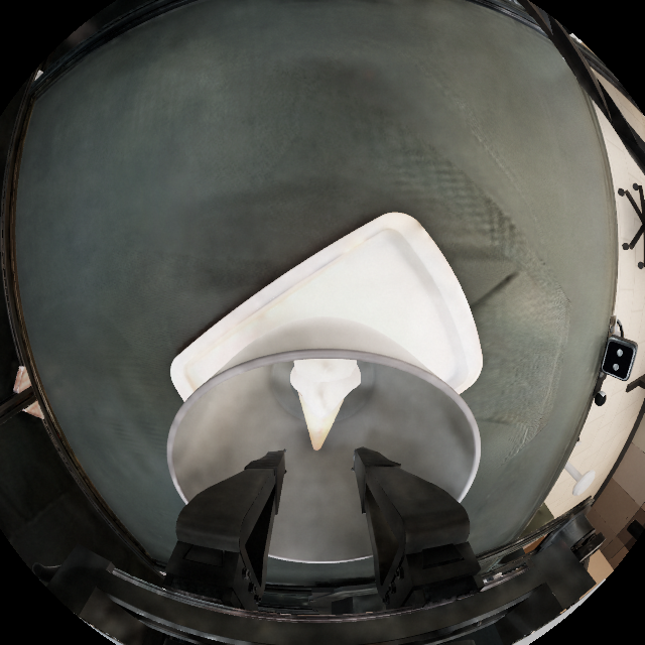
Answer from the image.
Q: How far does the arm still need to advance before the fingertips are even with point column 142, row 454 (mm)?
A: 70 mm
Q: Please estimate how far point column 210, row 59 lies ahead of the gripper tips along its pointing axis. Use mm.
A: 55 mm
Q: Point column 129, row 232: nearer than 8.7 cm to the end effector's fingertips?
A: nope
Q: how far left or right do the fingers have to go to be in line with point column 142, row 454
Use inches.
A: left by 7.7 in
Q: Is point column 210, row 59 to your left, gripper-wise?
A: yep
